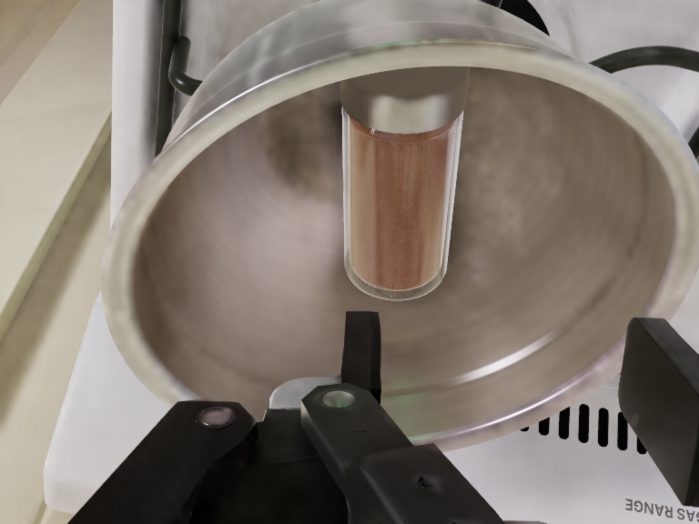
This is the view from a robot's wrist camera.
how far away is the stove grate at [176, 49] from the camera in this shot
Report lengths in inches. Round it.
Approximately 12 in.

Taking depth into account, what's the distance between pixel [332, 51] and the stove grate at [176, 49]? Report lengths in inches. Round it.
Approximately 6 in.

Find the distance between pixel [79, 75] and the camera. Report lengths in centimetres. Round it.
Approximately 71 cm.

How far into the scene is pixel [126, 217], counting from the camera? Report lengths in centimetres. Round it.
Approximately 20 cm.

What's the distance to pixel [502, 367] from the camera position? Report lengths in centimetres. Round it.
Approximately 30 cm.

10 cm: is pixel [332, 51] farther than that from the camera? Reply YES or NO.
YES.

